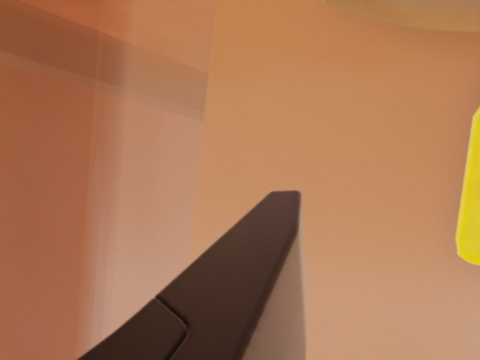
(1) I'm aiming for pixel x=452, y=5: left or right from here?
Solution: right
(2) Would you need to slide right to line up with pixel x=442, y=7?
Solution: Yes
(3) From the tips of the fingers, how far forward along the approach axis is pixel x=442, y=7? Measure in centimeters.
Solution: 8.1
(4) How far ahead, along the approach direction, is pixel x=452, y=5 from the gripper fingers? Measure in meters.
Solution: 0.080
